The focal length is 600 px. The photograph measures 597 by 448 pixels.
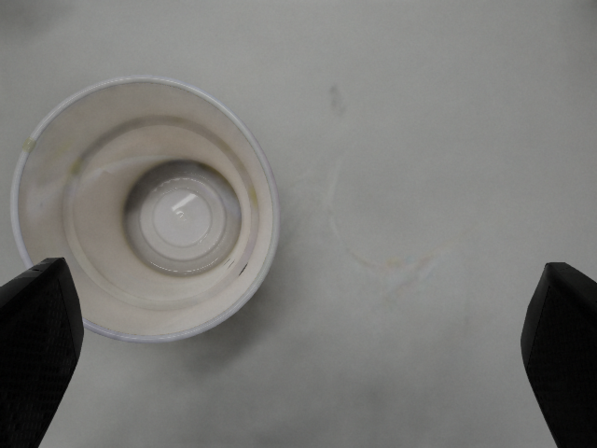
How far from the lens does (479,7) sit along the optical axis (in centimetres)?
26.1

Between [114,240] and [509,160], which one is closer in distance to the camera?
[114,240]

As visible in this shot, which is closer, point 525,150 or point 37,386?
point 37,386

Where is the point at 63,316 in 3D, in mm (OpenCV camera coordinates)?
(-46, 18, 116)

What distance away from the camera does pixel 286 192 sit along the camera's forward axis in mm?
253

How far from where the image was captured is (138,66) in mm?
250

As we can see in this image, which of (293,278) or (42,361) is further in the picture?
(293,278)

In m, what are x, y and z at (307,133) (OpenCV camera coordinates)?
(0.004, -0.039, 0.254)

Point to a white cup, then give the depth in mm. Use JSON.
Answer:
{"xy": [169, 236], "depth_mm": 240}

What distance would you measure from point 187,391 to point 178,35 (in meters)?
0.149

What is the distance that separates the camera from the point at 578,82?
264mm

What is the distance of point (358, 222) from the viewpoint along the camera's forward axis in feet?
0.837

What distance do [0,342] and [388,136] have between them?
193mm

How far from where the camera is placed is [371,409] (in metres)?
0.254

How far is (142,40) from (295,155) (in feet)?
0.263

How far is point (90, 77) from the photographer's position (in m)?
0.248

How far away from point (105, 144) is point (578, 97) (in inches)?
7.95

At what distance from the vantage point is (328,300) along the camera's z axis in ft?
0.832
